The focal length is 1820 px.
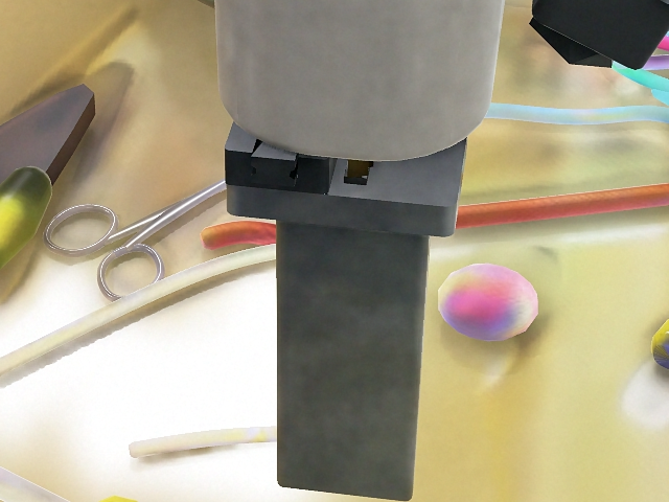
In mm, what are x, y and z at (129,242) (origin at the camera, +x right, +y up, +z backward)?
(-79, 3, -699)

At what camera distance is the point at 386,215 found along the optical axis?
0.293m

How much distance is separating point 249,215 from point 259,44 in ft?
0.108

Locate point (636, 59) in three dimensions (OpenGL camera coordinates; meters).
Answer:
(0.056, 0.036, -0.338)

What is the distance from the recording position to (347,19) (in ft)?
0.884

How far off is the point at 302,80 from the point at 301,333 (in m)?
0.073

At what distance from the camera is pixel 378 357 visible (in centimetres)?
33.8

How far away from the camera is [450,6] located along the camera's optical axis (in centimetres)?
27.1

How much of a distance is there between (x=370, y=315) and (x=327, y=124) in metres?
0.060

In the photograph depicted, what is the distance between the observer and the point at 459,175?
0.298m

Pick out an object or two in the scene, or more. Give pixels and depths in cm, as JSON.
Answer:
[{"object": "small steel scissors", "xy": [144, 228], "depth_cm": 70.5}, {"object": "rust red stick", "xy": [525, 205], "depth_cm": 71.6}, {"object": "orange-red pipe cleaner", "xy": [209, 233], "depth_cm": 69.6}, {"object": "cream stick", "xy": [128, 300], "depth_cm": 67.0}]

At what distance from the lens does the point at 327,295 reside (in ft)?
1.083

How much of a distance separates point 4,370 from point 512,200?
0.211m

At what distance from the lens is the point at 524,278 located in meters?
0.677

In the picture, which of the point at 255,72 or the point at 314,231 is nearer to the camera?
the point at 255,72

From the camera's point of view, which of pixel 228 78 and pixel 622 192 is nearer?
pixel 228 78

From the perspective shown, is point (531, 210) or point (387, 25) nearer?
point (387, 25)

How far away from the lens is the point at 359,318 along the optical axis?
33.3 centimetres
